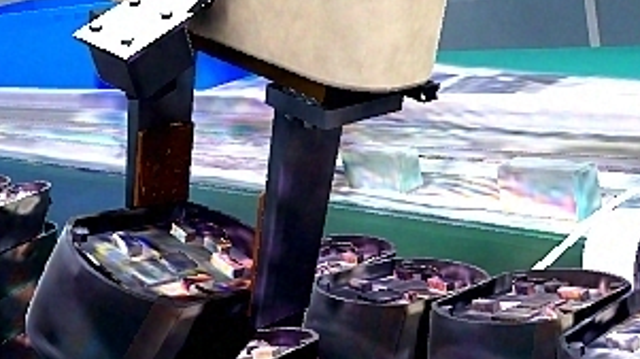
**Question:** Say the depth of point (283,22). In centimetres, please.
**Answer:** approximately 30.5cm

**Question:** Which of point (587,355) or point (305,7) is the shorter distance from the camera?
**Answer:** point (305,7)

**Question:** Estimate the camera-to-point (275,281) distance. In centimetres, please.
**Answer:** approximately 35.3cm

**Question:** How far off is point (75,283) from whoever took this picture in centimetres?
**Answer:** approximately 34.1cm

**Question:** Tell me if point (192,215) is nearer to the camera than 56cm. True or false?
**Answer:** true

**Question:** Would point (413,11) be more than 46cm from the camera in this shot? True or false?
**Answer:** false

